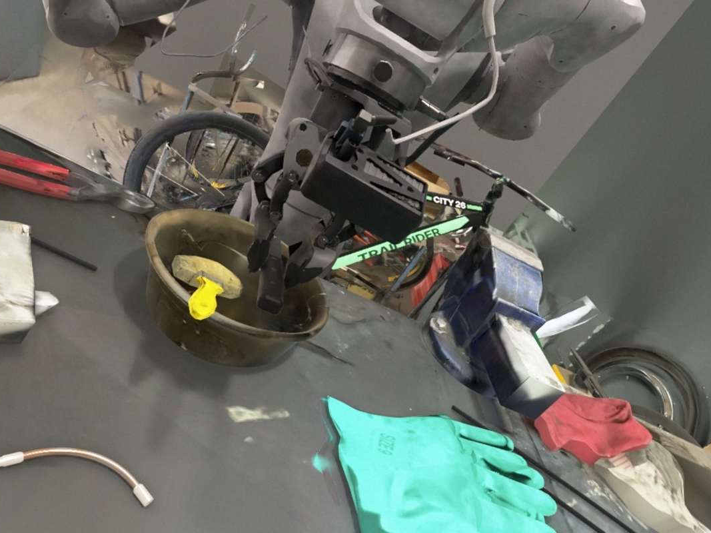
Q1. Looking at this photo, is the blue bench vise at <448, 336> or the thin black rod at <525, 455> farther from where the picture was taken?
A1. The blue bench vise is the farther one.

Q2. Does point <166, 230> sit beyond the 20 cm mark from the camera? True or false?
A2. True.

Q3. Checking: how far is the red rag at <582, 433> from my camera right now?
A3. It's 63.2 cm away.

